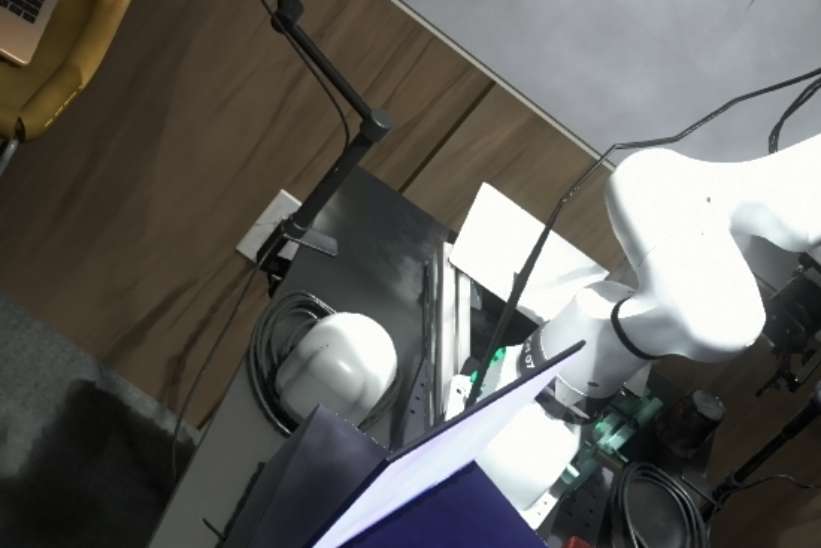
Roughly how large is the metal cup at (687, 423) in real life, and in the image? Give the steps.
Real size ≈ 9.4 cm
Edge pixels: (665, 446), (716, 395)
Apparent size = √((716 − 665)² + (446 − 395)²) = 72 px
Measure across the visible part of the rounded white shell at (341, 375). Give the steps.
Real size ≈ 10.8 cm
Edge pixels: (298, 341), (376, 403)
Apparent size = √((376 − 298)² + (403 − 341)²) = 100 px
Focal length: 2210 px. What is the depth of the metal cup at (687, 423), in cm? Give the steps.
Distance from the camera = focal length × real size / apparent size = 2210 × 9.4 / 72 = 288.5 cm
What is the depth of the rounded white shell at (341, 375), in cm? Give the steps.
Distance from the camera = focal length × real size / apparent size = 2210 × 10.8 / 100 = 238.7 cm
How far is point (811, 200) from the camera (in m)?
2.344
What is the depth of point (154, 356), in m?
3.574
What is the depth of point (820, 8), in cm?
292.7
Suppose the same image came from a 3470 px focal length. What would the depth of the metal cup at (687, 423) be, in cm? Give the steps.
Distance from the camera = focal length × real size / apparent size = 3470 × 9.4 / 72 = 453.0 cm
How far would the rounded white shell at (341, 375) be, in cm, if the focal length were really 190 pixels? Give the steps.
Distance from the camera = focal length × real size / apparent size = 190 × 10.8 / 100 = 20.5 cm
